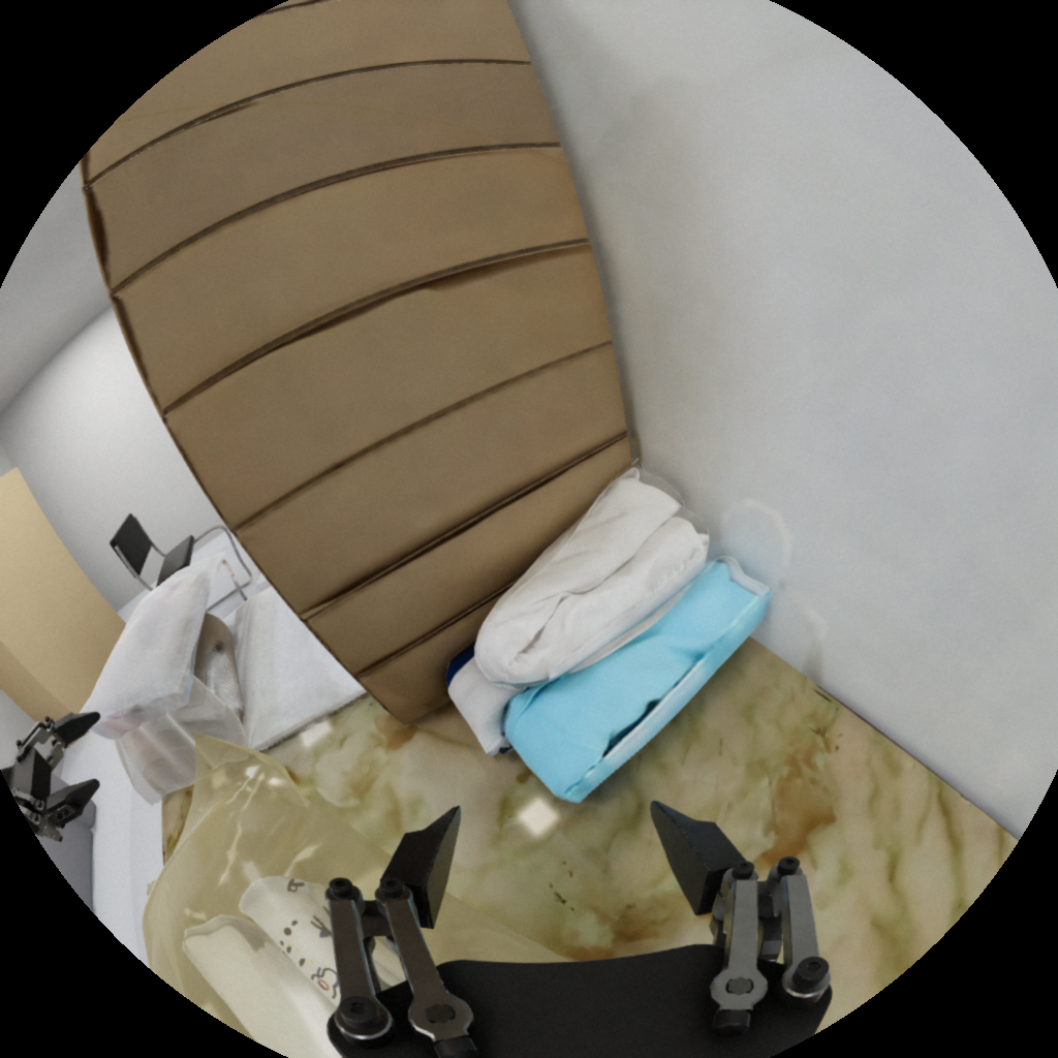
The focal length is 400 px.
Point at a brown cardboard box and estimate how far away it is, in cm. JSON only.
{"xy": [392, 623], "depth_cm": 29.6}
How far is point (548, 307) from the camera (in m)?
0.253
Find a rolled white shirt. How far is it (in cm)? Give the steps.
Pixel: (580, 574)
Edges: (546, 549), (627, 630)
Size in pixels = √((627 − 546)² + (630 − 549)²) = 115 px
Physical size ≈ 9.3 cm
Distance = focal length × physical size ÷ size in pixels = 400 × 9.3 ÷ 115 = 32.3 cm
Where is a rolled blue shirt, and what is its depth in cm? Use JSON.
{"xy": [545, 720], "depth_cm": 27.5}
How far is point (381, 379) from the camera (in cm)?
21.9
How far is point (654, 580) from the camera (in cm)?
28.9
